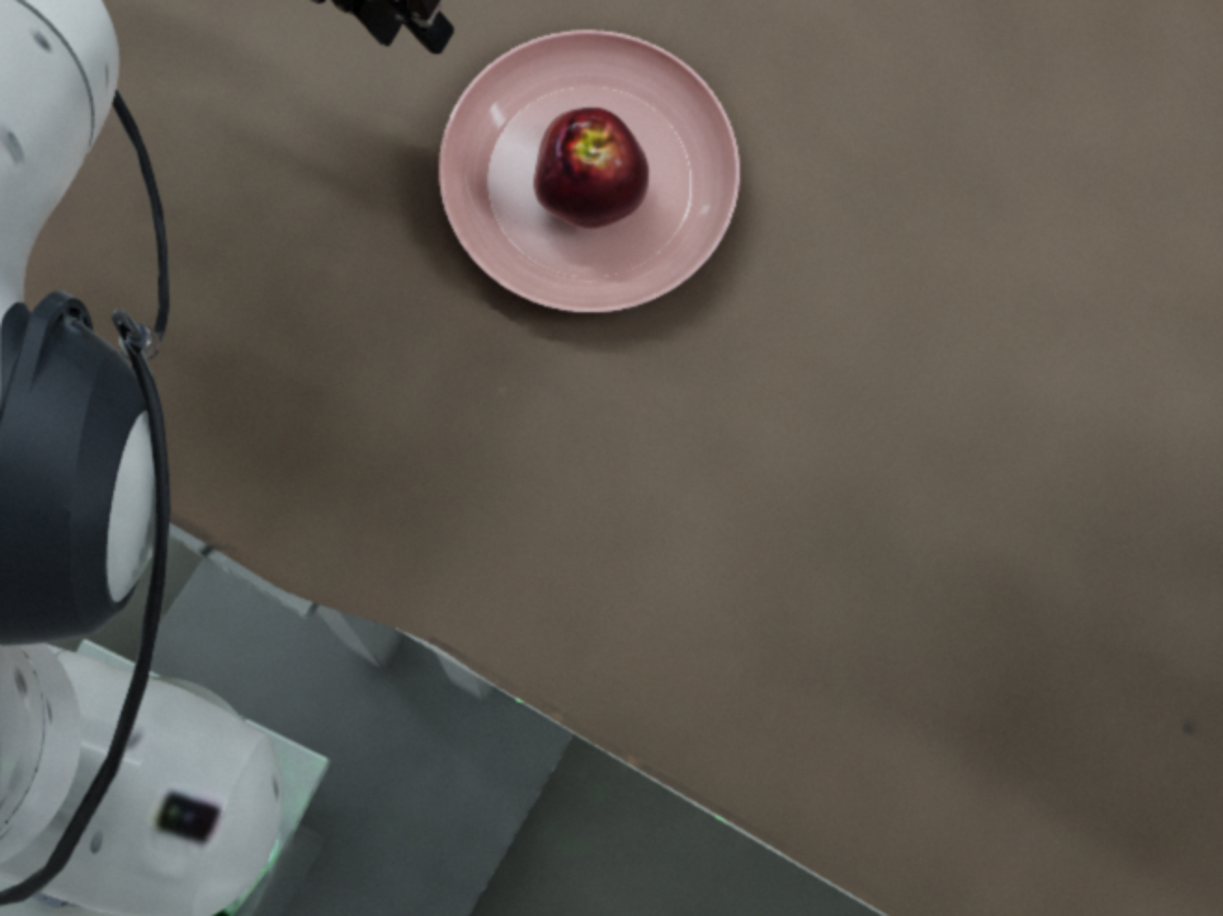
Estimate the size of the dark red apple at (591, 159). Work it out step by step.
Physical size ≈ 8.0 cm
Opposite edges: (591, 108), (591, 228)
Apparent size = 228 − 108 = 120 px
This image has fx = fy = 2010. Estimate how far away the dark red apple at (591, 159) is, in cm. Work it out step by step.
Depth = focal length × physical size ÷ apparent size = 2010 × 8.0 ÷ 120 = 134.0 cm
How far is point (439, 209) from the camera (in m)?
1.334
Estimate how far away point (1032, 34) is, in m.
1.409
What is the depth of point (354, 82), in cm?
135.9
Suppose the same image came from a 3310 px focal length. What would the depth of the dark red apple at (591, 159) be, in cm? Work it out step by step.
Depth = focal length × physical size ÷ apparent size = 3310 × 8.0 ÷ 120 = 220.7 cm
